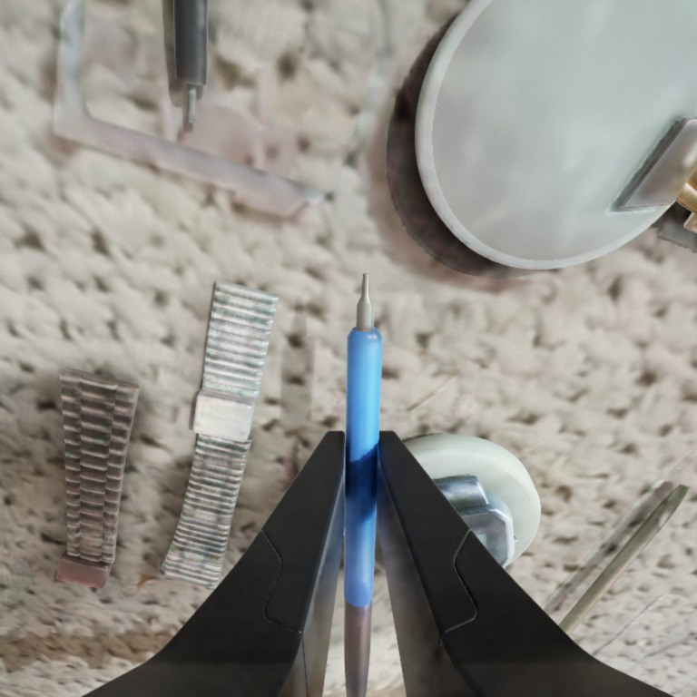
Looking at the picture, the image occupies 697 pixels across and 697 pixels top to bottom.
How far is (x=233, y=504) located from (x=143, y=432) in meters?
0.04

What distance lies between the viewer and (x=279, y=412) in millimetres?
128

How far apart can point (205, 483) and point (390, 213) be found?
0.10 meters

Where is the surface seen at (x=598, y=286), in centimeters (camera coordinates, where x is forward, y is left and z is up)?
(11.0, -6.1, 1.5)

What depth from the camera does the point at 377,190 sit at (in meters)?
0.10

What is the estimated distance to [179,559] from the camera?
0.501 feet

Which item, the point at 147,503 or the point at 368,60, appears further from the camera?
the point at 147,503

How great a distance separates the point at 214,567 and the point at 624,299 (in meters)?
0.15

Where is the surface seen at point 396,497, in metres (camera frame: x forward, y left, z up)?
(0.079, -0.008, -0.026)

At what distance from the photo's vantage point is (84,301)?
0.11 m

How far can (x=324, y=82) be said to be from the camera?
0.298 ft

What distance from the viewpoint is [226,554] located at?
156 millimetres

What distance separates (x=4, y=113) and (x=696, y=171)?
140 millimetres

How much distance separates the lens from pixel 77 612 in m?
0.17

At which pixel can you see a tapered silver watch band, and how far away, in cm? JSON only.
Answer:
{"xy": [89, 426], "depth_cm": 12.7}

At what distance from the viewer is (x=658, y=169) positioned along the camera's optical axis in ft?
0.28

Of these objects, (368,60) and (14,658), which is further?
(14,658)

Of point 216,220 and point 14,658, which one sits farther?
point 14,658
